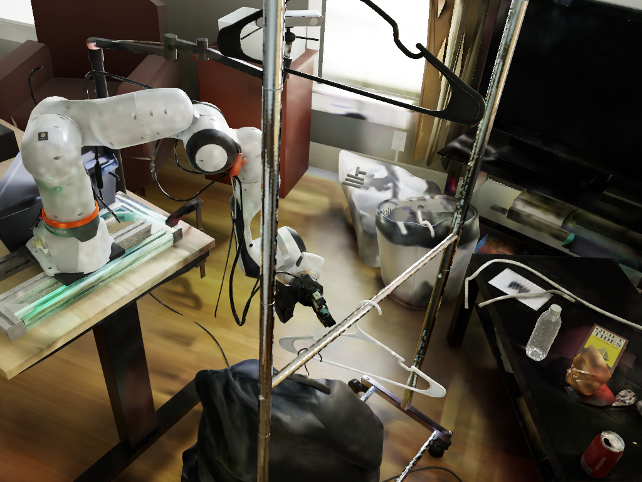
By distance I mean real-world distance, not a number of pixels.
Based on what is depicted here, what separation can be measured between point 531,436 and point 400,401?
0.430 m

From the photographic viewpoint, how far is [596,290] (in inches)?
77.26

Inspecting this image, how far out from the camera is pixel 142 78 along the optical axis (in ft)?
9.239

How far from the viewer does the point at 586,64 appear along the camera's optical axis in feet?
7.104

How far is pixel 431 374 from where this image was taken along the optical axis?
7.159 ft

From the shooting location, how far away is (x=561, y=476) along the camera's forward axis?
141.7cm

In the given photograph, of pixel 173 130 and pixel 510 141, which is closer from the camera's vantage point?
pixel 173 130

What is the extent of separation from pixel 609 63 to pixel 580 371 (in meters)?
1.206

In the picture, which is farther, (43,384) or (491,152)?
(491,152)

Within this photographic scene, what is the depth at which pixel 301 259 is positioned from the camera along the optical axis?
149.3 centimetres

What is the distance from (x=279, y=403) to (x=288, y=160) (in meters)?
2.010

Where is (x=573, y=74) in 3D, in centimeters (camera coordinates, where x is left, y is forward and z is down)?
(-99.2, 221.5, -65.2)

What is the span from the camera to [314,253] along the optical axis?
272.6 cm

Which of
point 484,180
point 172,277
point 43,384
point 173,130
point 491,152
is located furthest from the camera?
point 484,180

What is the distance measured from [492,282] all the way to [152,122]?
127.9cm

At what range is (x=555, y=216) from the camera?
2483mm

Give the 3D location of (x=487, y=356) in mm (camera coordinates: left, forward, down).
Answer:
(-673, 2277, 465)
